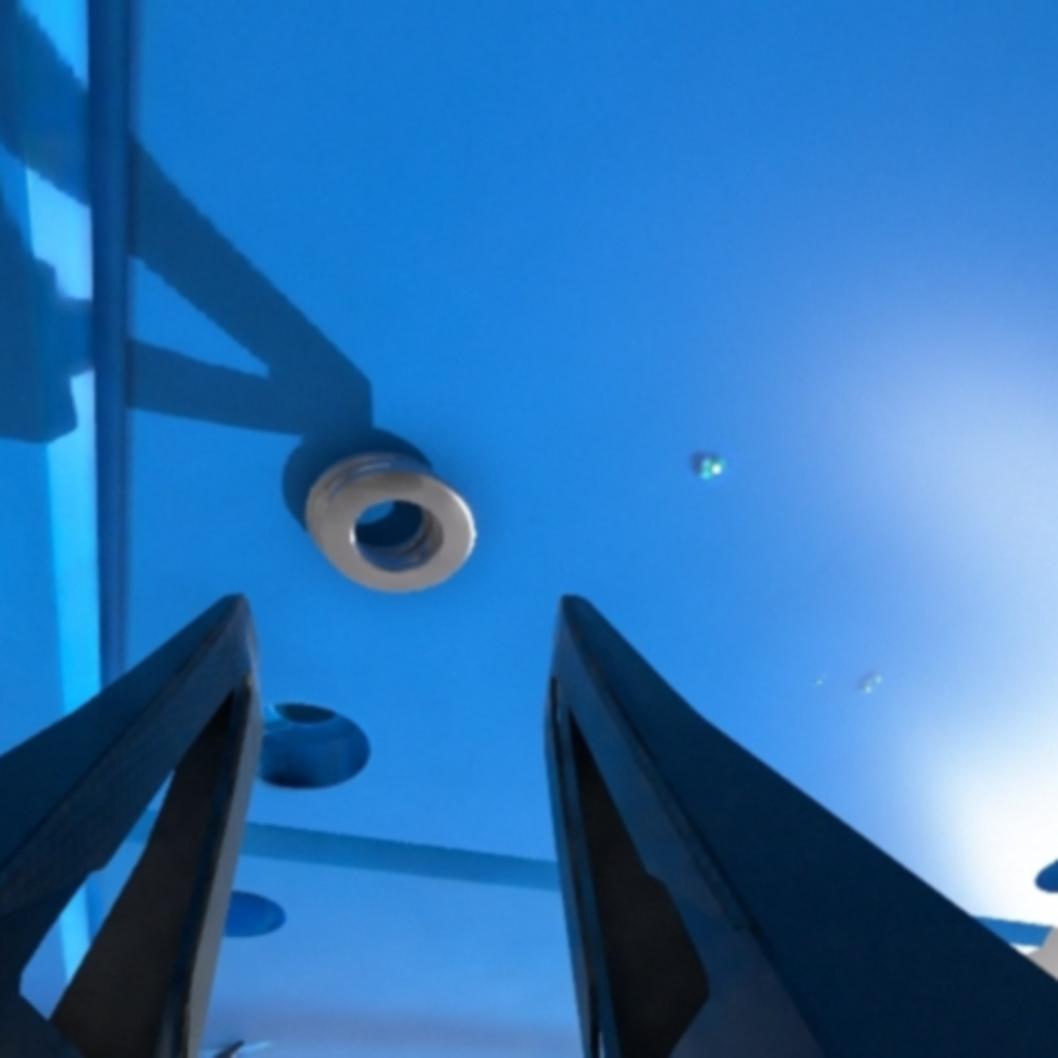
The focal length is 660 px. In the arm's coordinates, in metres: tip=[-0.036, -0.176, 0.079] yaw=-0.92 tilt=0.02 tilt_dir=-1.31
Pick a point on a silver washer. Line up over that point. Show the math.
Silver washer: pixel (433, 488)
Going straight down, the gripper lands at: (403, 497)
Offset right in the picture ≈ 0.006 m
Offset up in the picture ≈ 0.008 m
Picture right, in the arm's axes = (cos(yaw), sin(yaw)) = (cos(-0.92), sin(-0.92)) = (0.606, -0.796)
Picture up, in the arm's axes = (-sin(yaw), cos(yaw)) = (0.796, 0.606)
Move = offset right × picture right + offset up × picture up = 0.006 × (0.606, -0.796) + 0.008 × (0.796, 0.606) = (0.010, 0.000) m
Goal = tip + move = (-0.036, -0.176) + (0.010, 0.000) = (-0.026, -0.176) m
Distance to move = √(0.010² + 0.000²) = 0.010 m
Lined up already (within 0.02 m)? 0.010 < 0.02, so yes
